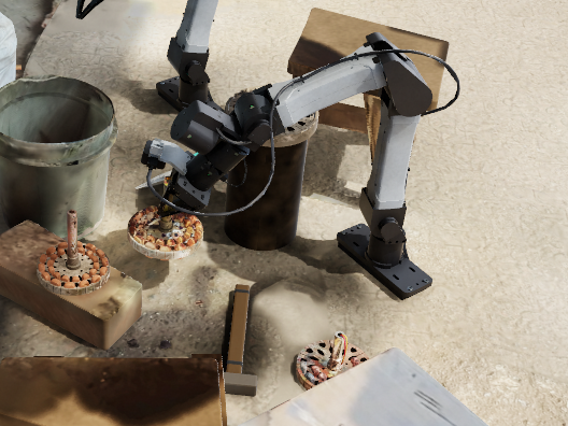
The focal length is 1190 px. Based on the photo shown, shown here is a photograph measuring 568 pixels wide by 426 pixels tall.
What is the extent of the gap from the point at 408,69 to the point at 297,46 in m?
0.412

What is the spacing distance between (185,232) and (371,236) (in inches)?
13.54

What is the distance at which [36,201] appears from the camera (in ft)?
6.896

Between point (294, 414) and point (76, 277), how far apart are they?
0.778 m

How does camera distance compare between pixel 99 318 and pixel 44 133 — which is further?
pixel 44 133

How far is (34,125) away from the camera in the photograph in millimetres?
2234

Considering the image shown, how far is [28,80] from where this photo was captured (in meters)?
2.178

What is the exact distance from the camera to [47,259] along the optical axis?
2010 mm

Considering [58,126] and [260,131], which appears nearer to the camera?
[260,131]

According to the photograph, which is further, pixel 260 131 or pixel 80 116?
pixel 80 116

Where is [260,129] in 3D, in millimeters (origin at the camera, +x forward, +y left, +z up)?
(1890, 37, 132)

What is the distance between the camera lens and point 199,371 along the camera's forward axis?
63.37 inches

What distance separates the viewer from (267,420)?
4.200 ft

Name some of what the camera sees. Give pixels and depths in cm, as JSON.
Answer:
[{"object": "hammer", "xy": [238, 322], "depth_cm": 202.6}, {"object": "grey plastic bucket", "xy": [47, 170], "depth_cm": 205.2}, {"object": "small stator", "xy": [161, 239], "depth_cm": 203.1}, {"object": "wooden block", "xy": [83, 318], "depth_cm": 195.5}, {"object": "orange segmented disc", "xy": [59, 273], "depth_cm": 197.7}]

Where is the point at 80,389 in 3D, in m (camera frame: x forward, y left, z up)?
(1.560, 0.270, -0.235)

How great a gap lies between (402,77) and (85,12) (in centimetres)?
67.7

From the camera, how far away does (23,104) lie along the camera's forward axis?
219.6 centimetres

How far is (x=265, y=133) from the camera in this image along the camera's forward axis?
189.7 centimetres
